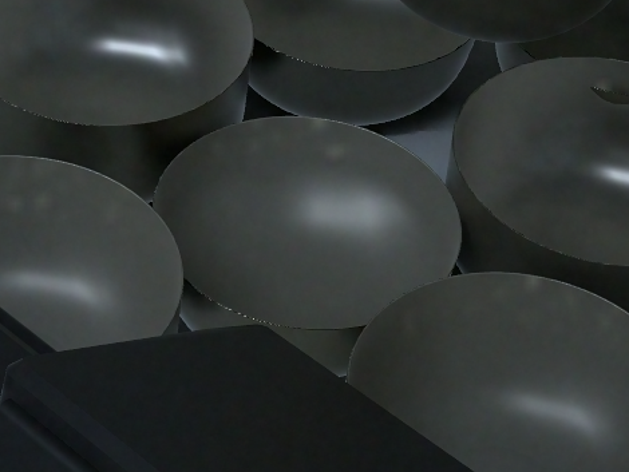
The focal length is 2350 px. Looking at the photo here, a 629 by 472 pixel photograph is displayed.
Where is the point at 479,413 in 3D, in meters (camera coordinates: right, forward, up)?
(0.065, 0.921, -0.070)

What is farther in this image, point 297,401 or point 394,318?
point 394,318

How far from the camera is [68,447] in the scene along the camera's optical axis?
0.504 metres

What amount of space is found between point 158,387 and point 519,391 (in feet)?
1.369

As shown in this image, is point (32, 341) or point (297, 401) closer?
point (297, 401)

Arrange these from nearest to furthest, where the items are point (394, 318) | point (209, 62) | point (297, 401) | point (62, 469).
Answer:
point (62, 469), point (297, 401), point (394, 318), point (209, 62)

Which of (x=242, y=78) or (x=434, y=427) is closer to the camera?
(x=434, y=427)

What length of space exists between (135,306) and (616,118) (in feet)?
0.776

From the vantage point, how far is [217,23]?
1.034 m

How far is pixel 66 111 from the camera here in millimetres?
1032

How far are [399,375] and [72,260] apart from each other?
0.465 feet

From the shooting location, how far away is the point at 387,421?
0.537 meters

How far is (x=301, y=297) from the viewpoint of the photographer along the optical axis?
38.22 inches

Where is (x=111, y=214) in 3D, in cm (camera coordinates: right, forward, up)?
(-8.0, 93.0, 0.9)

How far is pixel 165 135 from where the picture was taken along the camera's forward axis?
95.5 cm

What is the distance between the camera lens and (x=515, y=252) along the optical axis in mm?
927

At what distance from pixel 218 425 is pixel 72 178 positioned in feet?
1.397

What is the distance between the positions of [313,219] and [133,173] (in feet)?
0.269

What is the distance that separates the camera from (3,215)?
94.0cm

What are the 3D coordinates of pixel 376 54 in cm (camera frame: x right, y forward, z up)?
(2.9, 109.0, 8.4)

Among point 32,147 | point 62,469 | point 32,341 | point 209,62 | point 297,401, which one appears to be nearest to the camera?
point 62,469

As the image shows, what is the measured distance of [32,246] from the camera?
3.098 feet

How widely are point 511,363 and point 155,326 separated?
0.461 ft
